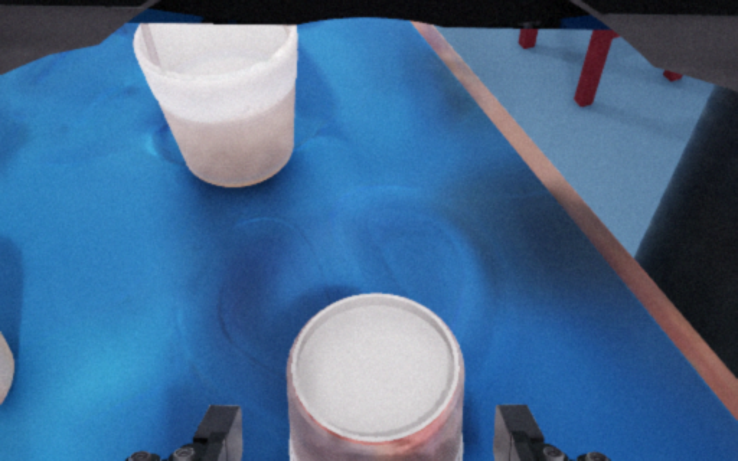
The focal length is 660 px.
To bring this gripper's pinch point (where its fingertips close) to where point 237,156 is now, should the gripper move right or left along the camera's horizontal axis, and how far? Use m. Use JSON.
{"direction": "left", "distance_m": 0.062}

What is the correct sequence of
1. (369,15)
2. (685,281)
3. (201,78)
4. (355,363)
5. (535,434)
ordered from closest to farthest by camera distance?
(369,15) < (535,434) < (355,363) < (201,78) < (685,281)

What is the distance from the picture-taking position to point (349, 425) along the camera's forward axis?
0.590ft

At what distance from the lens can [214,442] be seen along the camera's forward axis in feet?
0.528

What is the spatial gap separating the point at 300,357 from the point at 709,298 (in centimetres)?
21.5

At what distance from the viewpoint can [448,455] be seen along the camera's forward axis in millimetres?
199

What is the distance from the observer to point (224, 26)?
32.7cm

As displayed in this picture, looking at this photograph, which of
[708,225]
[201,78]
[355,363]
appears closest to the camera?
[355,363]

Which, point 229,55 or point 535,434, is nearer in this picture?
point 535,434

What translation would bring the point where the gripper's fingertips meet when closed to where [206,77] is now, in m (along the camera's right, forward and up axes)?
(-0.066, 0.086, 0.118)

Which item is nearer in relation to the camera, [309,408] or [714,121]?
[309,408]

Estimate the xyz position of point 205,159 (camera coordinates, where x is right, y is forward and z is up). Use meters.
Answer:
(-0.078, 0.314, 0.034)

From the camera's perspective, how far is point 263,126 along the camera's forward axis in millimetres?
303

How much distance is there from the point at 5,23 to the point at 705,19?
0.017 meters

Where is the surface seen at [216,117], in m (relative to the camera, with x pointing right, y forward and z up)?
(-0.066, 0.289, 0.049)

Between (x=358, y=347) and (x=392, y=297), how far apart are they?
0.019 m

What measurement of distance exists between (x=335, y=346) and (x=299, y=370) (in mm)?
13

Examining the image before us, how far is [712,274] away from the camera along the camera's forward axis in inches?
11.94

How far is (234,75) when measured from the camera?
10.74 inches

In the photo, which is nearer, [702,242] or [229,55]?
[702,242]

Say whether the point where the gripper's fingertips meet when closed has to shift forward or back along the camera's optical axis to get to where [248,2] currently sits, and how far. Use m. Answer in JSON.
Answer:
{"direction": "back", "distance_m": 0.168}

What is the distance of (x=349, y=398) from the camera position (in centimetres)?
18.5

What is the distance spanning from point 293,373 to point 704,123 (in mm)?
224

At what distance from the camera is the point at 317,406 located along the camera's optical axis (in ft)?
0.602

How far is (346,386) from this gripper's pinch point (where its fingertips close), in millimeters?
13

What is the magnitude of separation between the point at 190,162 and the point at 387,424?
19.2 cm

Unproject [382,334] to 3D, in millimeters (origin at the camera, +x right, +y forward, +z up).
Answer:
(4, 199, -31)
